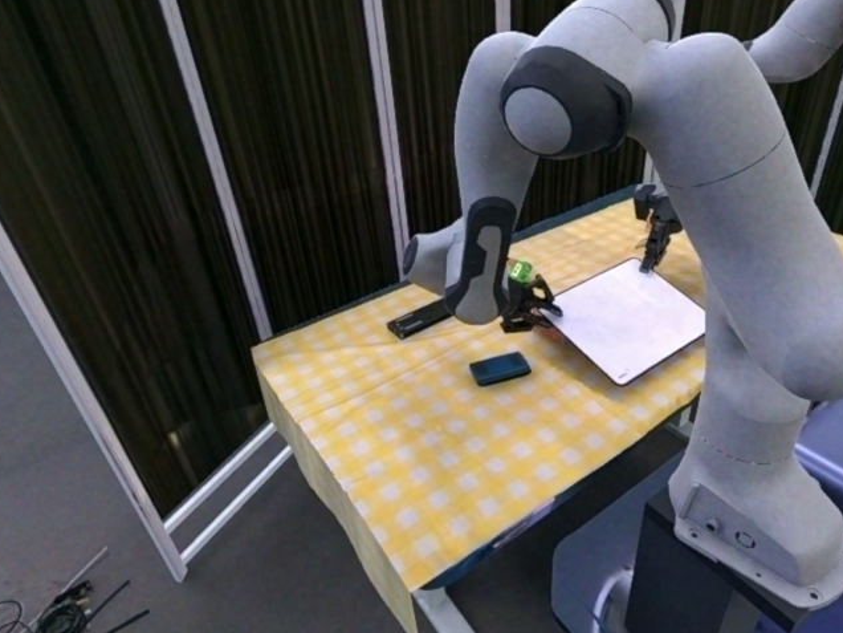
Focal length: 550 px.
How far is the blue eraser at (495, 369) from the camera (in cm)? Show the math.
True size ≈ 11.2 cm
Endpoints: (471, 376), (527, 362)
Size in the image = sqrt((527 - 471)^2 + (376 - 362)^2) = 58 px
Depth = focal length * true size / size in the image = 550 * 11.2 / 58 = 106.2 cm
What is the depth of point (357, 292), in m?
1.803
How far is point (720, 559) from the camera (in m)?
0.688
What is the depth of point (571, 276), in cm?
135.2
